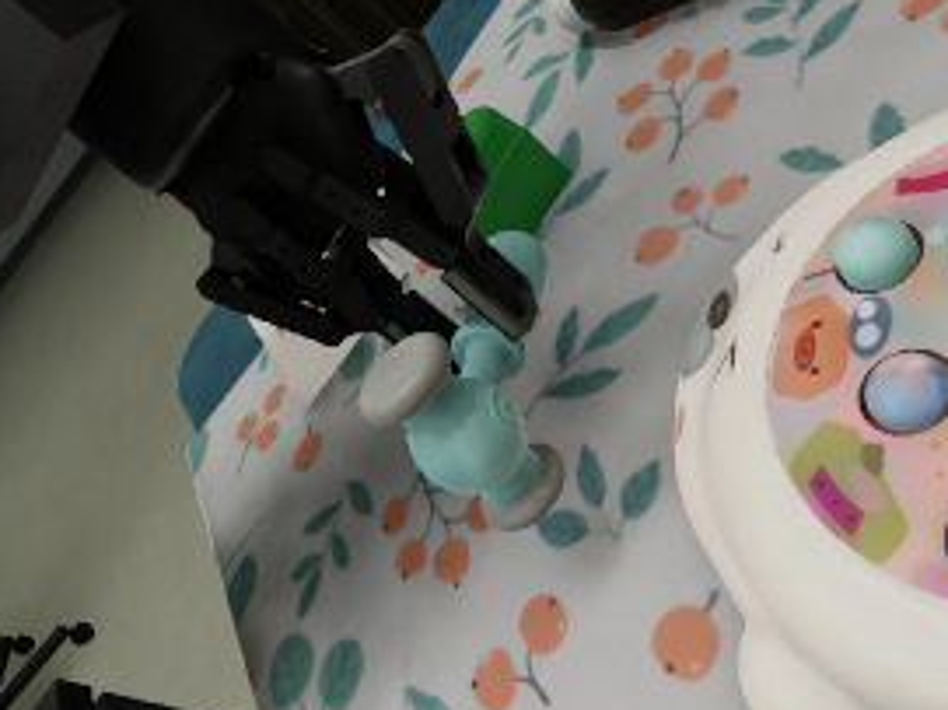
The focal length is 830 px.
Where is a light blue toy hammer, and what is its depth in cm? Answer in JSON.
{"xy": [407, 382], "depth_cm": 25.3}
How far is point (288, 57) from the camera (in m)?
0.256
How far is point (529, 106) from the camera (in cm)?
51.7
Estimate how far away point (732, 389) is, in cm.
25.8
